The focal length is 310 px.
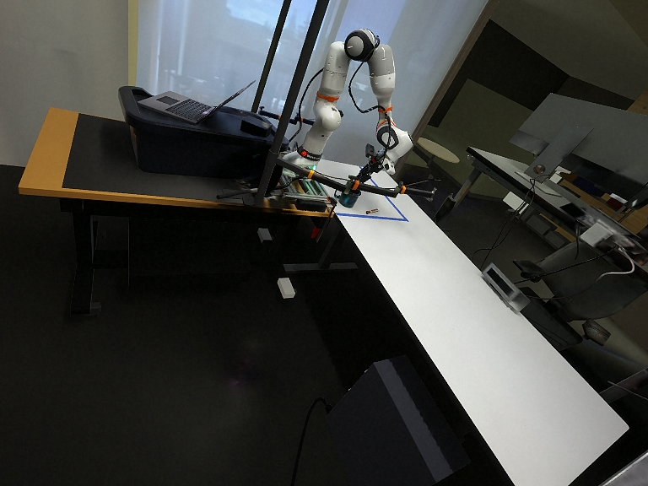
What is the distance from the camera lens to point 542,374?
4.103 feet

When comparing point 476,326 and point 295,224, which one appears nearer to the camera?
point 476,326

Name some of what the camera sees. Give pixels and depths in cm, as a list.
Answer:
- small black box (250, 127): 138.7 cm
- laptop (164, 105): 127.1 cm

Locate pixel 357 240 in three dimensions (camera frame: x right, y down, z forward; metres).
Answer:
(0.158, -0.010, 1.482)

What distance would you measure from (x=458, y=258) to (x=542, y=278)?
0.935 meters

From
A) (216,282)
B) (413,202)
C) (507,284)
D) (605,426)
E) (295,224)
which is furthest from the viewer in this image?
(413,202)

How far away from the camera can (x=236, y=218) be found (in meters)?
1.679

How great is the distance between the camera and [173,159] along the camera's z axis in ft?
4.099

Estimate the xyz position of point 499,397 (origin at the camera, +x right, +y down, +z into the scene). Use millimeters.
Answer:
(602, 530, 1067)

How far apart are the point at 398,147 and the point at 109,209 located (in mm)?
1339

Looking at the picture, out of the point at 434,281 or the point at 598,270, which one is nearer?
the point at 434,281

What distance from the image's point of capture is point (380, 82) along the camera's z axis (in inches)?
52.50

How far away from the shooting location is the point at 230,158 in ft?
4.466

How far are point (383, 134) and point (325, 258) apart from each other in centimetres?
109.3

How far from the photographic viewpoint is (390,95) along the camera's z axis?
1.434 m

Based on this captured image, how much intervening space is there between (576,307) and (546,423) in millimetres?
1342

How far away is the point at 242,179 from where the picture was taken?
4.853 feet

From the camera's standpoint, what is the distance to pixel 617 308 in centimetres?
189.4
